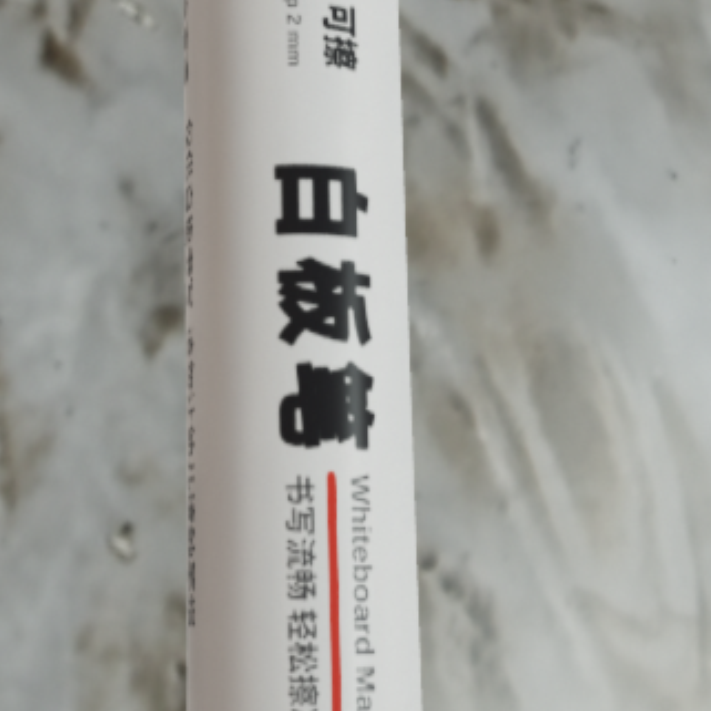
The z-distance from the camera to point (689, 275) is 0.19 m.
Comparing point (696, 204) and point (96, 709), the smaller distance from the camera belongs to point (96, 709).
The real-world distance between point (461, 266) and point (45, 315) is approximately 0.05 m.
